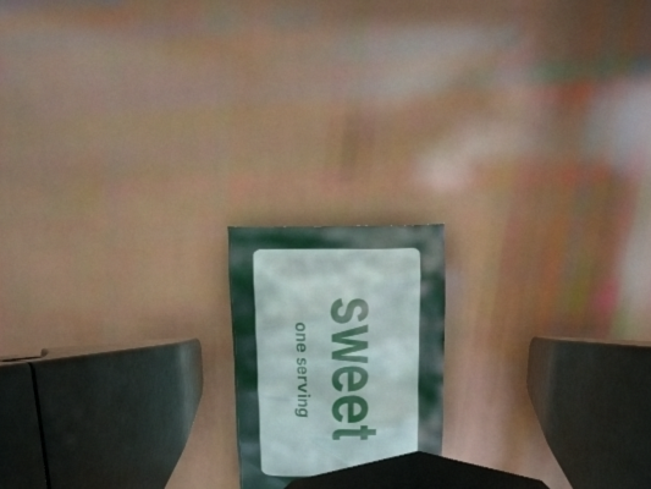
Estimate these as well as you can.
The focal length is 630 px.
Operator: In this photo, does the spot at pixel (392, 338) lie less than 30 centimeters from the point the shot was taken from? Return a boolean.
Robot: true
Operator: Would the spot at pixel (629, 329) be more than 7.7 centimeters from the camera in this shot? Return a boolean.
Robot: true
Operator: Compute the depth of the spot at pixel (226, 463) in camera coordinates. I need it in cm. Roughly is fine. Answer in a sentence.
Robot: The z-distance from the camera to the spot at pixel (226, 463) is 13 centimeters.
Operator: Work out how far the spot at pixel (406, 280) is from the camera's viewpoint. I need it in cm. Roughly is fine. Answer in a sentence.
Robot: In this image, the depth of the spot at pixel (406, 280) is roughly 11 centimeters.
